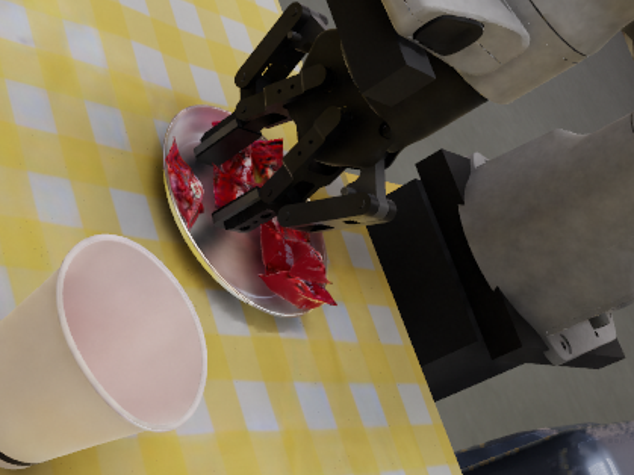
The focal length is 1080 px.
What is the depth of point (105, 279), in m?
0.44
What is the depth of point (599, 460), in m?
0.80
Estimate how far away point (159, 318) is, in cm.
43.8
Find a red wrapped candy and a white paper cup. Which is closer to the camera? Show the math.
Red wrapped candy: at (306, 260), depth ~ 62.6 cm
White paper cup: at (118, 310), depth ~ 44.4 cm
Depths: 44.4 < 62.6
Answer: white paper cup
